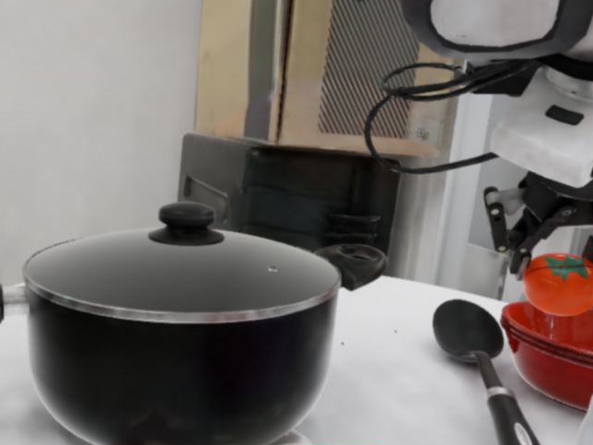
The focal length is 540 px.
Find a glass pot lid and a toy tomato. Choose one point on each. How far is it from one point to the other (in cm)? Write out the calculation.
Glass pot lid: pixel (87, 275), depth ≈ 35.4 cm
Toy tomato: pixel (578, 262), depth ≈ 46.7 cm
Offset in the image plane ≈ 40.0 cm
Depth offset = 46.7 - 35.4 = 11.3 cm
Total distance = √(offset in the image plane² + depth offset²) = √(40.0² + 11.3²) = 41.6 cm
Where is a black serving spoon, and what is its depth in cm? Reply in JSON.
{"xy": [459, 341], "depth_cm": 62.1}
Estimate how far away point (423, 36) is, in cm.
35.1
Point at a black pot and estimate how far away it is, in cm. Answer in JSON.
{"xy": [194, 418], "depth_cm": 32.6}
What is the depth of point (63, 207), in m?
1.596
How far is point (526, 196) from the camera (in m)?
0.427
